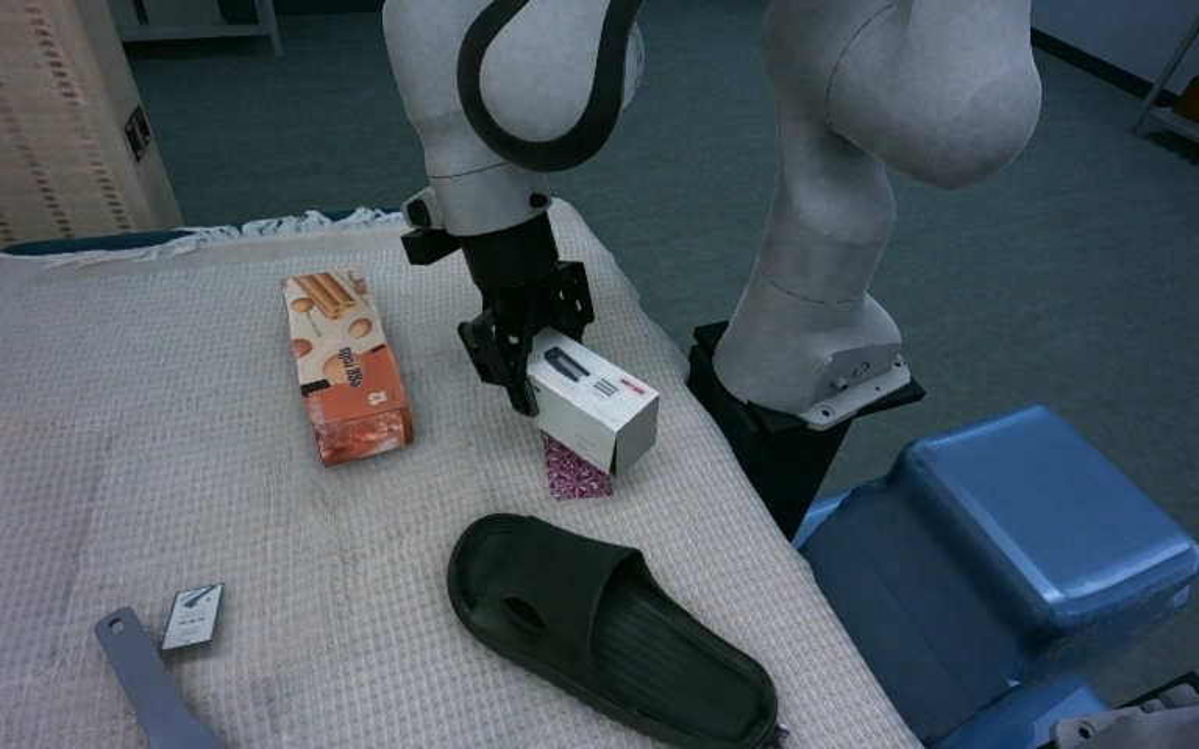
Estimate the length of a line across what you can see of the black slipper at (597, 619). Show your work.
Physical span: about 29.3 cm
Opposite edges: (457, 539), (788, 728)
Apparent span = sqrt((788 - 457)^2 + (728 - 539)^2) = 381 px
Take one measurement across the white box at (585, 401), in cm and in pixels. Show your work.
Physical span: about 8.1 cm
Opposite edges: (558, 441), (611, 365)
Apparent span = sqrt((611 - 558)^2 + (441 - 365)^2) = 93 px
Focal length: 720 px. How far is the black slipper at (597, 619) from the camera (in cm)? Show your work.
Distance = focal length * physical span / apparent span = 720 * 29.3 / 381 = 55.4 cm
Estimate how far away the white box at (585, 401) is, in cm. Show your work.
Distance = focal length * physical span / apparent span = 720 * 8.1 / 93 = 62.7 cm
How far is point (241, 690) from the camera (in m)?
0.521
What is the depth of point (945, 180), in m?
0.523
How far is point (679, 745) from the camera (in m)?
0.508
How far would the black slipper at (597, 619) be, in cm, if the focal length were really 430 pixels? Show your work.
Distance = focal length * physical span / apparent span = 430 * 29.3 / 381 = 33.1 cm
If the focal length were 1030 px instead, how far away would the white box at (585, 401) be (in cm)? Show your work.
Distance = focal length * physical span / apparent span = 1030 * 8.1 / 93 = 89.7 cm
